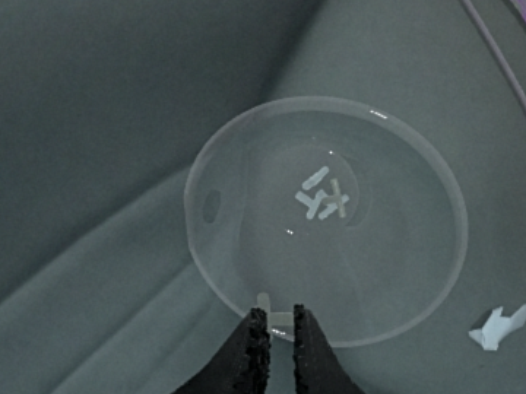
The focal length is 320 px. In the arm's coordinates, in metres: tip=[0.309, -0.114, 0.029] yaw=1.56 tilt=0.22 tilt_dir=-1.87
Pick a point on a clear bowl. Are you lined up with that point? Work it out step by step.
Clear bowl: pixel (412, 273)
Going straight down, the gripper lands at: (321, 215)
Error right in the picture: about 0.044 m
Error up in the picture: about -0.010 m
Picture right, in the arm's axes = (cos(yaw), sin(yaw)) = (cos(1.56), sin(1.56)) = (0.011, 1.000)
Picture up, in the arm's axes = (-sin(yaw), cos(yaw)) = (-1.000, 0.011)
Move = error right * picture right + error up * picture up = 0.044 * (0.011, 1.000) + (-0.010) * (-1.000, 0.011) = (0.010, 0.044) m
Goal = tip + move = (0.309, -0.114) + (0.010, 0.044) = (0.319, -0.070) m
Distance to move = sqrt(0.010^2 + 0.044^2) = 0.045 m
Lined up (within 0.02 m)? 0.045 >= 0.02, so no
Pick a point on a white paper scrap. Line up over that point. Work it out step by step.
White paper scrap: pixel (497, 333)
Going straight down, the gripper lands at: (321, 215)
Error right in the picture: about 0.115 m
Error up in the picture: about -0.072 m
Picture right, in the arm's axes = (cos(yaw), sin(yaw)) = (cos(1.56), sin(1.56)) = (0.011, 1.000)
Picture up, in the arm's axes = (-sin(yaw), cos(yaw)) = (-1.000, 0.011)
Move = error right * picture right + error up * picture up = 0.115 * (0.011, 1.000) + (-0.072) * (-1.000, 0.011) = (0.073, 0.114) m
Goal = tip + move = (0.309, -0.114) + (0.073, 0.114) = (0.382, 0.000) m
Distance to move = sqrt(0.073^2 + 0.114^2) = 0.135 m
Lined up before the move (within 0.02 m)? 0.135 >= 0.02, so no
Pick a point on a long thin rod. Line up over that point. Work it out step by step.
Long thin rod: pixel (491, 43)
Going straight down, the gripper lands at: (321, 215)
Error right in the picture: about 0.074 m
Error up in the picture: about 0.089 m
Picture right, in the arm's axes = (cos(yaw), sin(yaw)) = (cos(1.56), sin(1.56)) = (0.011, 1.000)
Picture up, in the arm's axes = (-sin(yaw), cos(yaw)) = (-1.000, 0.011)
Move = error right * picture right + error up * picture up = 0.074 * (0.011, 1.000) + 0.089 * (-1.000, 0.011) = (-0.088, 0.075) m
Goal = tip + move = (0.309, -0.114) + (-0.088, 0.075) = (0.221, -0.039) m
Distance to move = sqrt((-0.088)^2 + 0.075^2) = 0.116 m
Lined up before the move (within 0.02 m)? 0.116 >= 0.02, so no
